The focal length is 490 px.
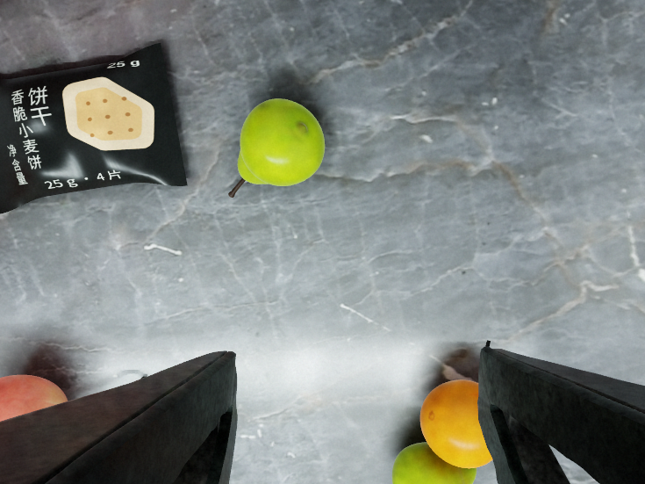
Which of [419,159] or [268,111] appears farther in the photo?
[419,159]

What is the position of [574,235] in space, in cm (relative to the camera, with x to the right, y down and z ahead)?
(10.0, -0.3, 19.5)

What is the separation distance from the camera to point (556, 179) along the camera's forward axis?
0.623 ft

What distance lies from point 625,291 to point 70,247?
0.229 metres

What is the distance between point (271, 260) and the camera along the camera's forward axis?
0.664 ft

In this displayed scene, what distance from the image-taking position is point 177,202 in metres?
0.198

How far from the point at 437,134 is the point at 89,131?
0.130 metres

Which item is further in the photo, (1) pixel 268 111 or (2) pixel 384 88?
(2) pixel 384 88

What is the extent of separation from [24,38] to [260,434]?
0.190 metres

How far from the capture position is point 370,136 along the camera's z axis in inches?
7.43

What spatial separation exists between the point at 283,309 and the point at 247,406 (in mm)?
49

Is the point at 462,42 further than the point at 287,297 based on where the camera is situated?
No

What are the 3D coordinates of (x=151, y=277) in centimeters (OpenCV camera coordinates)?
(-7.2, 1.5, 20.6)

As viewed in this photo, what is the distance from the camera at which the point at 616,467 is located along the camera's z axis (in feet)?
0.196

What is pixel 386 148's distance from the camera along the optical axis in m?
0.189

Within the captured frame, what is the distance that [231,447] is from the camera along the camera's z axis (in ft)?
0.325

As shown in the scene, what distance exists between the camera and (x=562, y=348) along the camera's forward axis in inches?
8.15
